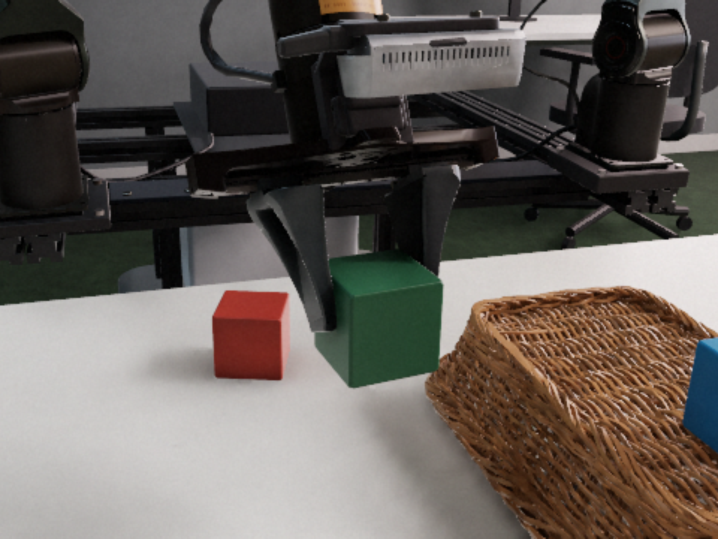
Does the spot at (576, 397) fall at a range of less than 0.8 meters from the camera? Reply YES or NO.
YES.

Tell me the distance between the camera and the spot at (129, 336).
Approx. 0.673 meters.

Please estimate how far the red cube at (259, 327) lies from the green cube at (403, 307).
Approx. 0.215 meters.

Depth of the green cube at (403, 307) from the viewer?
Approx. 0.401 meters.

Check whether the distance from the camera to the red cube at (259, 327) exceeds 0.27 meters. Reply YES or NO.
YES.

